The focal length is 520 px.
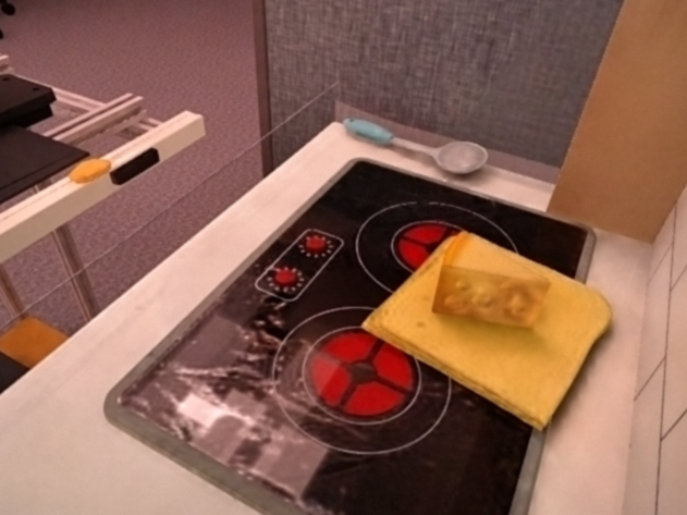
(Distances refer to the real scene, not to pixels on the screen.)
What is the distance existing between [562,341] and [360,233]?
143 millimetres

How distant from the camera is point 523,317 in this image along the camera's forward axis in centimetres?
28.0

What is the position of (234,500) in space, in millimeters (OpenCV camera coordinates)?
(-46, 103, 219)

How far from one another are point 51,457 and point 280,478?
10.3 cm

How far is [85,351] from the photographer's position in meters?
0.274

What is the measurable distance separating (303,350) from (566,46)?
34.2 cm

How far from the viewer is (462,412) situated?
252 millimetres

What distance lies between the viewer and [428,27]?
0.476 metres

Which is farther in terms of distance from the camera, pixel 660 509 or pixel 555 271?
pixel 555 271

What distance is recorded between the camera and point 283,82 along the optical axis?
0.584 metres

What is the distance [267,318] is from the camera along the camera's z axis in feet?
0.957

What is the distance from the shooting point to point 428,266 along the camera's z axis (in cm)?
32.6

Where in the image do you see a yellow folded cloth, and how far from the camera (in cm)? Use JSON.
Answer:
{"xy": [506, 360], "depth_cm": 26.7}

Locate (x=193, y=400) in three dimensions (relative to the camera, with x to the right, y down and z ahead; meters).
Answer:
(-0.073, 0.069, 0.250)

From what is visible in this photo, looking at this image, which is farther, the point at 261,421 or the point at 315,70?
the point at 315,70

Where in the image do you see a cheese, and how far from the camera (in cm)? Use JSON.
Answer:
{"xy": [513, 296], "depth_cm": 27.2}

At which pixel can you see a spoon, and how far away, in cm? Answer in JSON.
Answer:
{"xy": [475, 155], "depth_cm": 42.7}

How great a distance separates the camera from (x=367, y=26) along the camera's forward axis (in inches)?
19.76

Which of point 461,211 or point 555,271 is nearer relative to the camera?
point 555,271

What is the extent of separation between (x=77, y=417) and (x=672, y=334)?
0.285 metres
